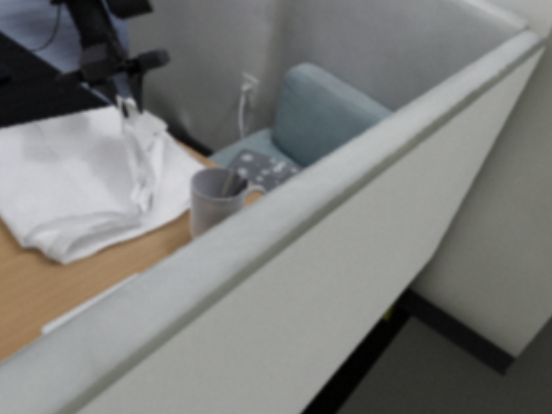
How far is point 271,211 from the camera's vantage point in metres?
0.520

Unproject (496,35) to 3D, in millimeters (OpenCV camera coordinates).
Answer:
(526, -409, 1170)

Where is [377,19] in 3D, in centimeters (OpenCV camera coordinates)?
(27.4, -50.1, 136.1)

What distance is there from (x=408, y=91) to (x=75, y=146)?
0.845m

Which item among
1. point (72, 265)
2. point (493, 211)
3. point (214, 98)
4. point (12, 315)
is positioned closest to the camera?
point (12, 315)

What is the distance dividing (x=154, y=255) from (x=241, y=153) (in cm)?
75.1

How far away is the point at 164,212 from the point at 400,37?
31.30 inches

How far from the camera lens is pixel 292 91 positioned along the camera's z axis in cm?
152.8

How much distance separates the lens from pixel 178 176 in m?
1.052

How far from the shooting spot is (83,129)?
1106 millimetres

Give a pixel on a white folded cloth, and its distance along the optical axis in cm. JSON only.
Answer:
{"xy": [96, 186], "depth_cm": 99.3}

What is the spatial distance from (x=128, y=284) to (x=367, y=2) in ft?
3.833

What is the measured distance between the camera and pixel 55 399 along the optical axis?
35.0 cm

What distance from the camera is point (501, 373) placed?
168.3 centimetres

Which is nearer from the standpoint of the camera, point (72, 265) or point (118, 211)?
point (72, 265)

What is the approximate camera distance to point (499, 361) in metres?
1.672

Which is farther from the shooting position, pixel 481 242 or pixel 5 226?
pixel 481 242

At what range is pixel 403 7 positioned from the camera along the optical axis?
4.255 ft
